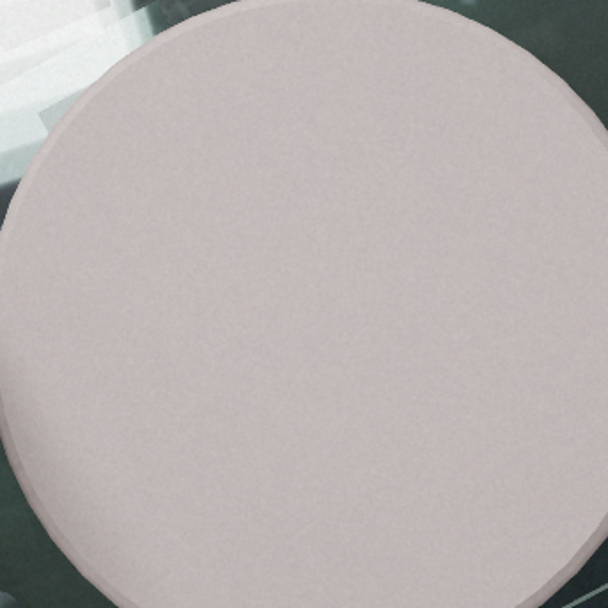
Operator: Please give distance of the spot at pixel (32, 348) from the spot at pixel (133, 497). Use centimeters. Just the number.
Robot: 1.0
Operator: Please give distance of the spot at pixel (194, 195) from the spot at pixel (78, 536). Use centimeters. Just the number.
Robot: 2.1
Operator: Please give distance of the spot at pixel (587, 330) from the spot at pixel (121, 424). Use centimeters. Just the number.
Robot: 2.7
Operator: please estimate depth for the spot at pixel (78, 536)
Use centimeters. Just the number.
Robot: 6.3
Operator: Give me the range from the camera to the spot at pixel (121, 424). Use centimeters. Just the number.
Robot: 6.4
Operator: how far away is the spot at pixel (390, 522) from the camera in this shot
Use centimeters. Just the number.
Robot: 6.2
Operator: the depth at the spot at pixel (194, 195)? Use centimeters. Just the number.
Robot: 6.4
